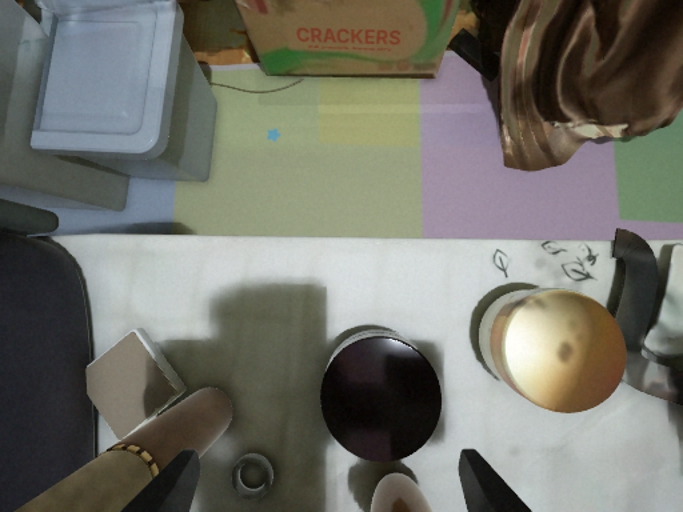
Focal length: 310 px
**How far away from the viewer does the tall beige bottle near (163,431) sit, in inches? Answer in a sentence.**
Looking through the camera, the tall beige bottle near (163,431) is about 6.3in away.

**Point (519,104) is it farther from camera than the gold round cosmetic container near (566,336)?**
yes

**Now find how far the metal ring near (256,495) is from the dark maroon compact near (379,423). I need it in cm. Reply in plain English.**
Straight-line distance, the dark maroon compact near (379,423) to the metal ring near (256,495): 10.3cm.

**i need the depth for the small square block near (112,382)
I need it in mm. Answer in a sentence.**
The distance from the camera to the small square block near (112,382) is 220mm.

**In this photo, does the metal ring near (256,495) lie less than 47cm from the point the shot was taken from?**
yes

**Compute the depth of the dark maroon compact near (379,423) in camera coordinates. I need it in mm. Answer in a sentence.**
The z-distance from the camera to the dark maroon compact near (379,423) is 187mm.

